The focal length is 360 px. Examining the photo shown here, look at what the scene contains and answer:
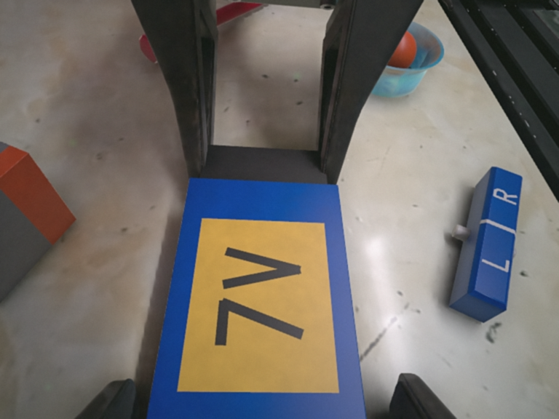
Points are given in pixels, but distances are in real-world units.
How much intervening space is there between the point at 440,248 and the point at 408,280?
0.020m

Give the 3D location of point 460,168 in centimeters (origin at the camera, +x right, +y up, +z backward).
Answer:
(8.1, 1.8, -16.1)

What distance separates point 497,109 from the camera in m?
0.186

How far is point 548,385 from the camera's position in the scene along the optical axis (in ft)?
0.365

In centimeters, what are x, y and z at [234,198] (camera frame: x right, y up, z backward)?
(-1.4, 0.4, -11.6)

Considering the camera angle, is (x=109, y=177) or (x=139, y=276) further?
(x=109, y=177)

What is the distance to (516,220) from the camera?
127mm

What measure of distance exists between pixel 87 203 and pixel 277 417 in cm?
10.3

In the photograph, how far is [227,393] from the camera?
0.275 feet

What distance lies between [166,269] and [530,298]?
128 mm

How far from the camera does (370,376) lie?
10.9 centimetres

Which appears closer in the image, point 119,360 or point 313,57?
point 119,360

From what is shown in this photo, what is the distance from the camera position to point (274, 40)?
20.7cm

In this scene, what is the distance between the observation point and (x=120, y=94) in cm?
17.2

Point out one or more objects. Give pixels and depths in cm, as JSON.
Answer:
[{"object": "rocker switch", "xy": [479, 266], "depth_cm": 11.6}]

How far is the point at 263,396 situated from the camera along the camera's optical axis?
0.084m

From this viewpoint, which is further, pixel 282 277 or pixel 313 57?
pixel 313 57

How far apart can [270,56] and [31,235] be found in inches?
5.72
